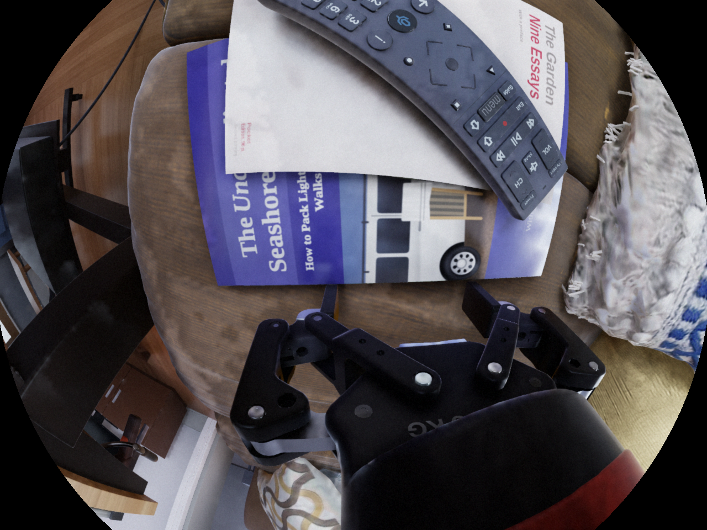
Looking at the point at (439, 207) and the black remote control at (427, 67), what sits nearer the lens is the black remote control at (427, 67).
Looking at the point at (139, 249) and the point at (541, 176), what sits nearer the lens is the point at (541, 176).
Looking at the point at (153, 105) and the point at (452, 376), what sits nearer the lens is the point at (452, 376).
